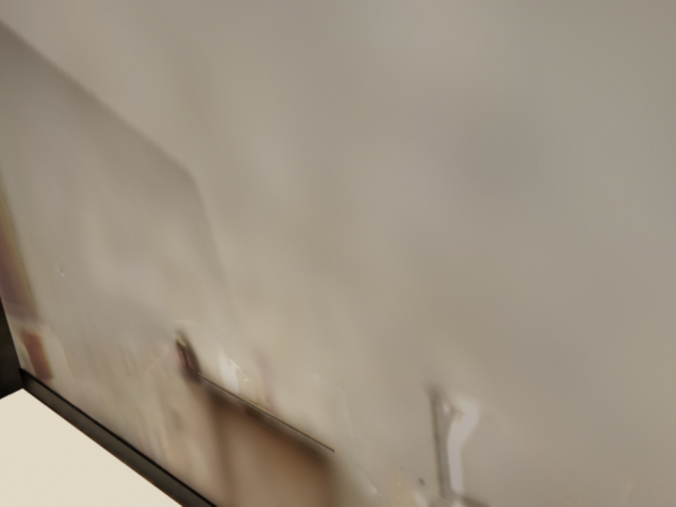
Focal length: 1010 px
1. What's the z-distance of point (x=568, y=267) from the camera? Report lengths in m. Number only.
2.18
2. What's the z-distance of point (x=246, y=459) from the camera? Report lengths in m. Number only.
3.70
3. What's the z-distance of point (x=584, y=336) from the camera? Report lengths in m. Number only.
2.22
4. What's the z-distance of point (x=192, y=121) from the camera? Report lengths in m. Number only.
3.11
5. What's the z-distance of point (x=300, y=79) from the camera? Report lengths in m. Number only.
2.63
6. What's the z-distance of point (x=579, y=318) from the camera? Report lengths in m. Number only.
2.22
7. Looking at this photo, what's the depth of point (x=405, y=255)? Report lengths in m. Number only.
2.58
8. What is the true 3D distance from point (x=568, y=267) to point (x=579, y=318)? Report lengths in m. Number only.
0.12
